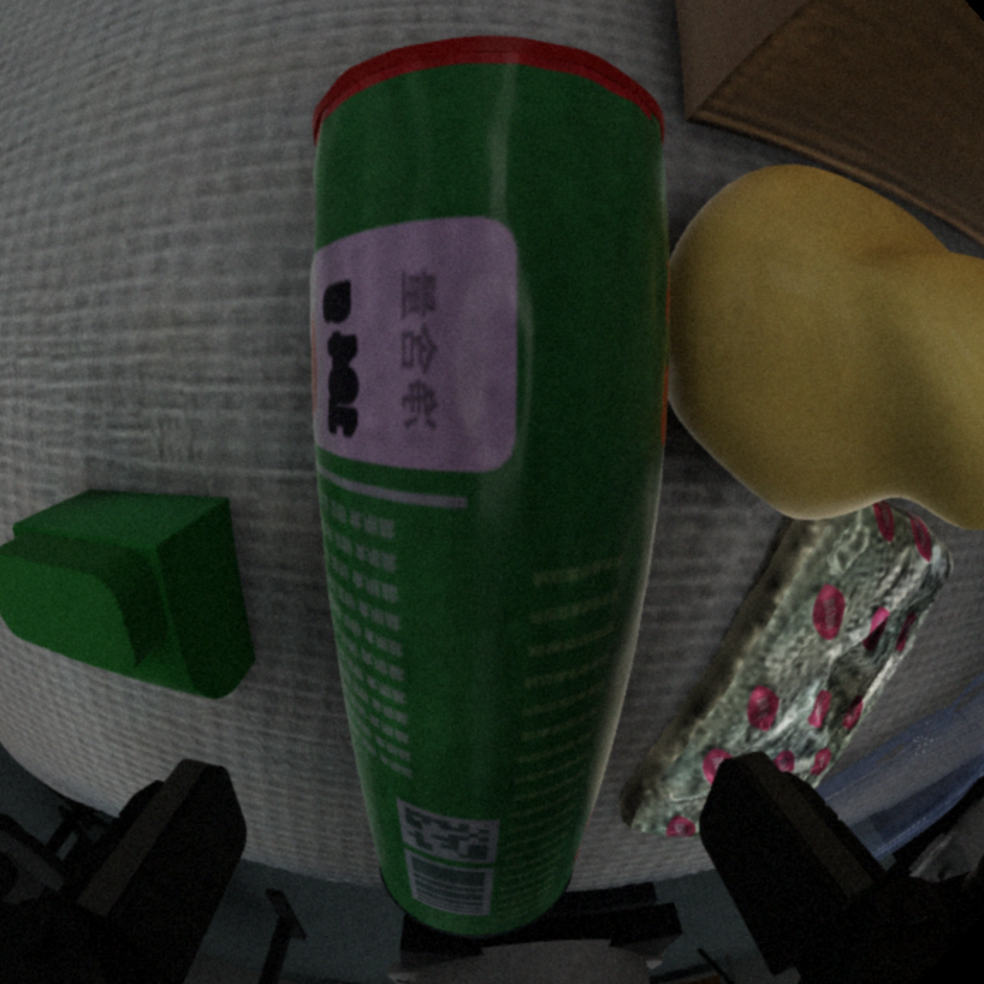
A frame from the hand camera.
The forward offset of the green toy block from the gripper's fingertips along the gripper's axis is 3.1 cm.
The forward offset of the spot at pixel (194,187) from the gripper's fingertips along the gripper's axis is 5.5 cm.
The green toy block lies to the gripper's left.
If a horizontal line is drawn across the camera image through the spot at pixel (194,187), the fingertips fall below it.
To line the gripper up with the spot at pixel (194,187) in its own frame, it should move 8.1 cm to the left and 13.7 cm up.
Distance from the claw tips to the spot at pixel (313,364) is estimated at 8.0 cm.
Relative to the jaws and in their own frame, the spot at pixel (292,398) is 4.8 cm to the left, 7.1 cm up and 6.1 cm forward.
